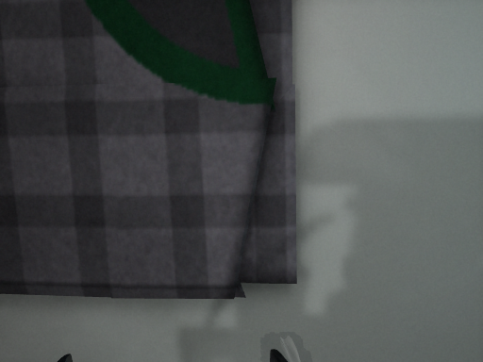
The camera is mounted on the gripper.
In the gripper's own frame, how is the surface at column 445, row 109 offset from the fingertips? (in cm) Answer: 10.4 cm right, 2.7 cm up, 10.6 cm forward.
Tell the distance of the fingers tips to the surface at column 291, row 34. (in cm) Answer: 13.5 cm.
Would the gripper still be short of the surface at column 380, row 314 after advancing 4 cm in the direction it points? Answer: Yes.
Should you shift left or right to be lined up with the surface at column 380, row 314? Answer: Right.
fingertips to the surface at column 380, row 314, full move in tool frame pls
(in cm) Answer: 8.2 cm right, 6.3 cm down, 8.7 cm forward.
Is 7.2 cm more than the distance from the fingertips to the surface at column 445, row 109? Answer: No.
